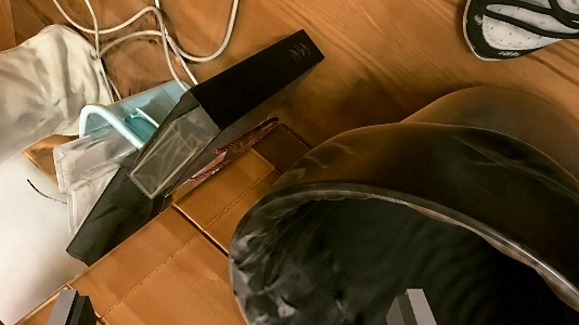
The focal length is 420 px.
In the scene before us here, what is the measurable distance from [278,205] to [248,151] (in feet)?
0.98

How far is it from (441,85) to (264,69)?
19.8 centimetres

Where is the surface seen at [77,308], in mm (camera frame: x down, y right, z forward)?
(38, -55, 101)

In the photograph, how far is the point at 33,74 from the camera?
0.71 meters

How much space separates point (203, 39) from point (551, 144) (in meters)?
0.48

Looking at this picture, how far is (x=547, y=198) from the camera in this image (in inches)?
9.47

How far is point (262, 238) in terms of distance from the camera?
345mm

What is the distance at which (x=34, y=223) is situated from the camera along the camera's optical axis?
880 millimetres

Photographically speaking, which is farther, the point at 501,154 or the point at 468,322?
the point at 468,322

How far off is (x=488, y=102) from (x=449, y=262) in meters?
0.20

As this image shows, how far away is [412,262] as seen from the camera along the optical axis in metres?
0.50

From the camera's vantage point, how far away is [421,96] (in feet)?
1.69

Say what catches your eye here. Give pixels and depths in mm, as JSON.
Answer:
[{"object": "tall white wrapped roll", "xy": [24, 82], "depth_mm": 693}, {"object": "black gift bag", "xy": [243, 111], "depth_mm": 430}]

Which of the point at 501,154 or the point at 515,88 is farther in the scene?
the point at 515,88

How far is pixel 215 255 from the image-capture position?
46.0 cm

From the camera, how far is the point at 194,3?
2.061ft

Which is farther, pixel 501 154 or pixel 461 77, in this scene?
pixel 461 77

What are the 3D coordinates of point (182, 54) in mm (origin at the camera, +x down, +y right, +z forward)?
(-168, -174, 675)
